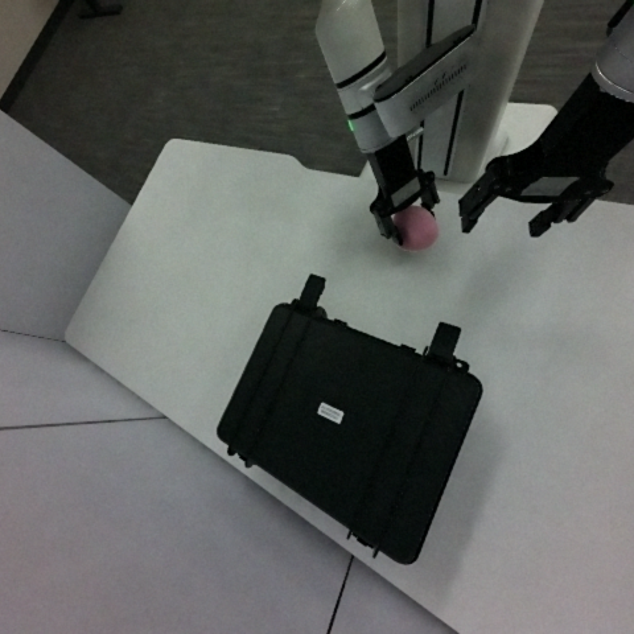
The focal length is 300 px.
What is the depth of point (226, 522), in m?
0.387
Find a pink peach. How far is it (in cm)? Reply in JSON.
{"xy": [414, 221], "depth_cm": 43.7}
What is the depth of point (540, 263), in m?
0.435
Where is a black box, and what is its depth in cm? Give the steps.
Position in the image: (383, 424)
Edges: (242, 374), (456, 458)
Apparent size = sqrt((456 - 242)**2 + (458 - 374)**2) = 230 px
True size ~ 26.3 cm
Distance = focal length * true size / apparent size = 300 * 26.3 / 230 = 34.3 cm
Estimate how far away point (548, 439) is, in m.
0.384
